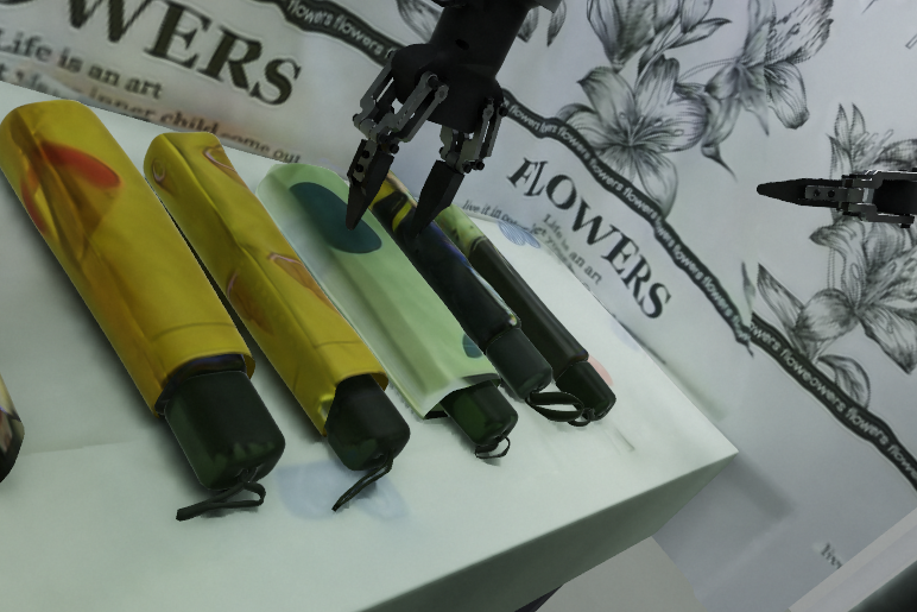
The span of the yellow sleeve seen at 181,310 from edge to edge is 6cm.
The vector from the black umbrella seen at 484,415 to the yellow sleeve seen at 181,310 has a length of 20cm.
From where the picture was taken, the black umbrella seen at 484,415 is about 49cm away.
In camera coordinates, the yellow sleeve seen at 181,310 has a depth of 36cm.
